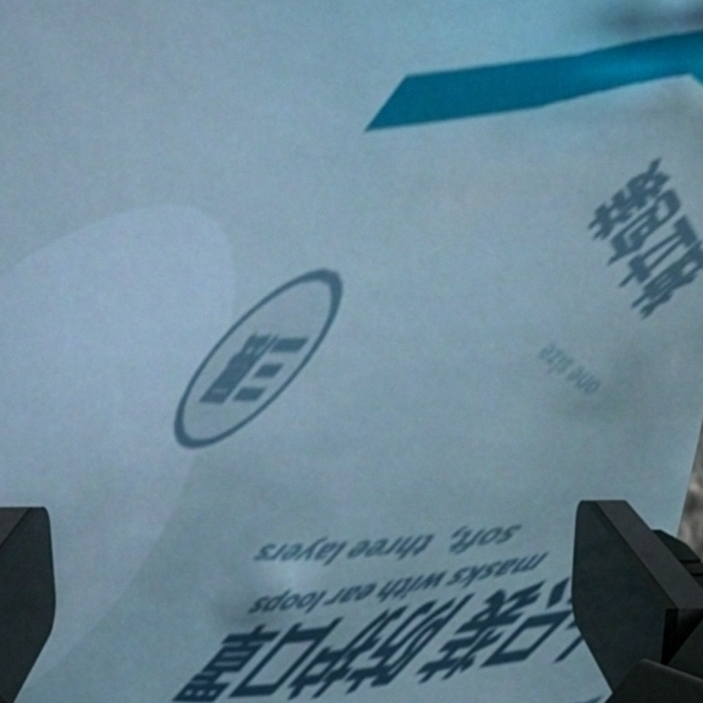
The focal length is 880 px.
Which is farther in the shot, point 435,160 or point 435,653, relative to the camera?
point 435,653

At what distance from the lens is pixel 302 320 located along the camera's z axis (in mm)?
181

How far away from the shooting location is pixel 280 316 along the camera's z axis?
18.0cm

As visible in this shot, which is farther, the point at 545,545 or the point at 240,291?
the point at 545,545

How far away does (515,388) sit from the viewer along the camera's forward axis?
193mm

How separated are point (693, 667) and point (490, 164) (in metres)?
0.112

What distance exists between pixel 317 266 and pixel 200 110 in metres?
0.038

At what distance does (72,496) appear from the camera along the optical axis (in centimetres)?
18.4

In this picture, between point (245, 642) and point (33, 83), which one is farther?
point (245, 642)

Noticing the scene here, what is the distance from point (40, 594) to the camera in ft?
0.450

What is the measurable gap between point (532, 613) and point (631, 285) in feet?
0.264

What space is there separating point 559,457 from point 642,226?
2.13 inches

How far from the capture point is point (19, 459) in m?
0.184

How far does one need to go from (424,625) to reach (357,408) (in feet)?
0.183

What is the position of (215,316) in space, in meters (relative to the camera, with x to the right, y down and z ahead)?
(-0.028, -0.007, 0.179)

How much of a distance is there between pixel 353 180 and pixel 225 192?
2.6 cm

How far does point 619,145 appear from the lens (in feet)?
0.601

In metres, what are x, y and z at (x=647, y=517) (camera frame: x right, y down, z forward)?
(0.070, 0.039, 0.210)

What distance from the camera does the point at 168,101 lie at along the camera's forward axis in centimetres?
17.2

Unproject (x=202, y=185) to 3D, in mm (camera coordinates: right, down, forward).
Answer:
(-30, -33, 174)

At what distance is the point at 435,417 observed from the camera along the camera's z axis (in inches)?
7.50
